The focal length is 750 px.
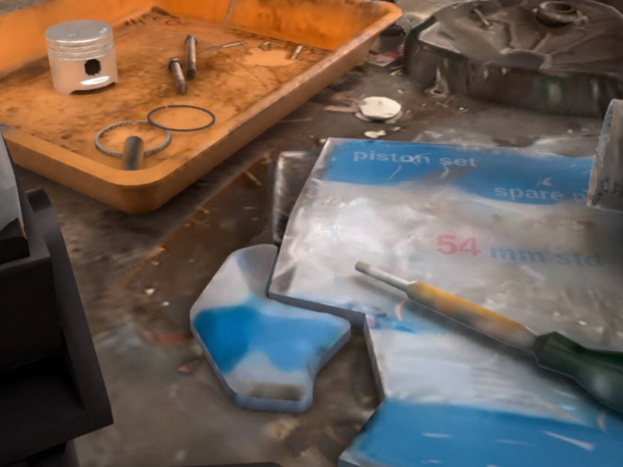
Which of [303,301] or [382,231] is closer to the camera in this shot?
[303,301]

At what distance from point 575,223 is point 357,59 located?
29.2 cm

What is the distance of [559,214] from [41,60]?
18.32 inches

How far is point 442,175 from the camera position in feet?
1.660

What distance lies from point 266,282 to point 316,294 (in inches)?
1.17

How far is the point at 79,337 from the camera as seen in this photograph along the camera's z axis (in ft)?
0.685

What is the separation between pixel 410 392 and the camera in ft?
1.124

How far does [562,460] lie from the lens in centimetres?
31.4

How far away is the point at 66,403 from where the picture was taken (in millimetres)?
213

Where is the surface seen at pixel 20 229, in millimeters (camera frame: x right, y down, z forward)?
(-67, -1, 171)

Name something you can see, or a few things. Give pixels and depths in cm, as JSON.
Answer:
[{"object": "yellow green screwdriver", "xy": [616, 369], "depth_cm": 32.9}, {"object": "silver piston", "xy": [82, 57], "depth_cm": 59.9}, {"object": "white scrap", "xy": [375, 110], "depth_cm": 59.8}, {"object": "piston pin", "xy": [131, 153], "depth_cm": 50.4}, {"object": "bolt", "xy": [178, 76], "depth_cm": 62.8}, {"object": "dark engine cover", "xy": [505, 66], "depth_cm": 62.1}]

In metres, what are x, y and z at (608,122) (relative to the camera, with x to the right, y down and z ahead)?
(0.169, -0.064, 0.436)

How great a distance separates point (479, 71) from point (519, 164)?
13.5cm

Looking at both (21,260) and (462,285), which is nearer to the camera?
(21,260)

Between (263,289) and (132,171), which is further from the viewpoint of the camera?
(132,171)

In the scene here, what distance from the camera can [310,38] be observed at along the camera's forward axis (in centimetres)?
72.9

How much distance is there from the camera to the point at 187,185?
0.504 meters

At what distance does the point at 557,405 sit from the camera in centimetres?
33.9
